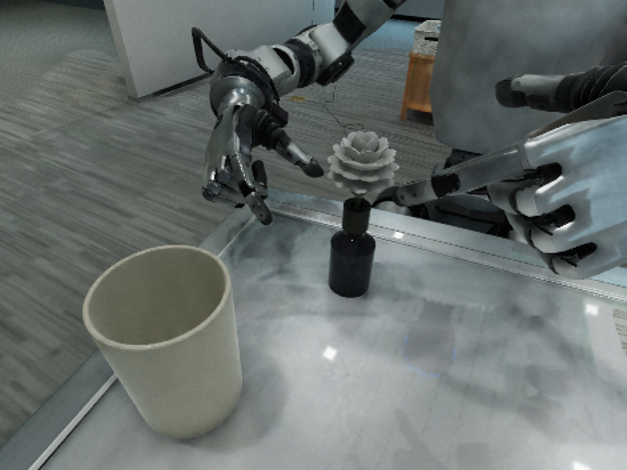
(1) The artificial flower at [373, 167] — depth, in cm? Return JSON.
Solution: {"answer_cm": 28.3}
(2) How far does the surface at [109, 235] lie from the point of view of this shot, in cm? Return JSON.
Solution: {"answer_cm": 176.7}
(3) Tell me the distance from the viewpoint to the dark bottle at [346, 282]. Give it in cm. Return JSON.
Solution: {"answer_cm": 36.3}
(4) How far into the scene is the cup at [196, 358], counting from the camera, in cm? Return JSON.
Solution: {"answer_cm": 22.0}
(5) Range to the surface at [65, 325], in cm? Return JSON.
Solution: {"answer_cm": 136.6}
